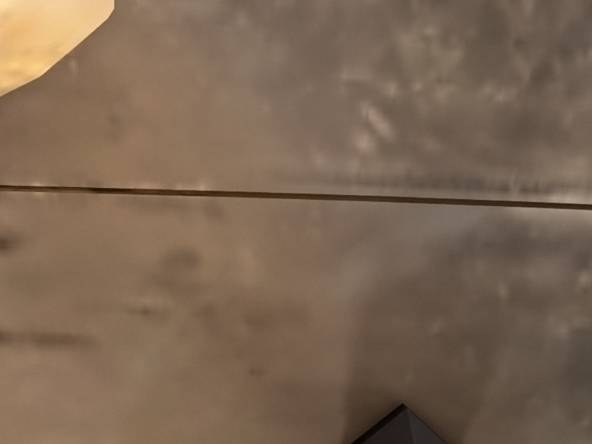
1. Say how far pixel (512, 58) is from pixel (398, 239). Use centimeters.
Looks like 10.3 centimeters.
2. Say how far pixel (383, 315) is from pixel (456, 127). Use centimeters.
Looks like 10.5 centimeters.
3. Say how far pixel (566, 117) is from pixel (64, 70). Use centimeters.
Looks like 23.3 centimeters.
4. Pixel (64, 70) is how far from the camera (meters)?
Depth: 0.488 meters.
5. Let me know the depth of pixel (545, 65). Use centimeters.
Somewhere near 48.9 centimeters.
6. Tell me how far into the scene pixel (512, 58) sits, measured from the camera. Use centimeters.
Somewhere near 48.8 centimeters.
